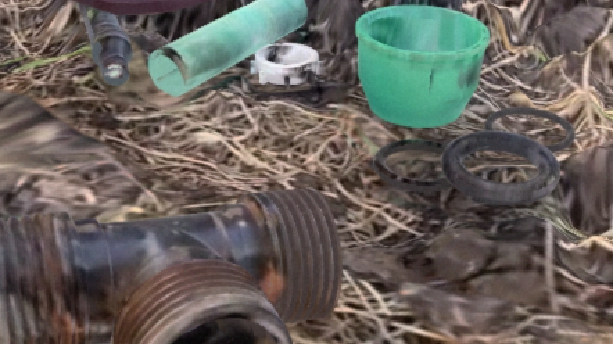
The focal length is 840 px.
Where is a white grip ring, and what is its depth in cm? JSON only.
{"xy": [266, 70], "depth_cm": 45.4}
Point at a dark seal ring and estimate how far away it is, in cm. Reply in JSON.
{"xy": [533, 156], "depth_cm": 38.3}
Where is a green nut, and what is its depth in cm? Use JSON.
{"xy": [405, 53], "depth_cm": 39.9}
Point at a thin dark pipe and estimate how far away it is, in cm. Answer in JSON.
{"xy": [117, 42], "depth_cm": 42.9}
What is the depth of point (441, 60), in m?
0.400
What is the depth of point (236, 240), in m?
0.253
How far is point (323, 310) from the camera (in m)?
0.266
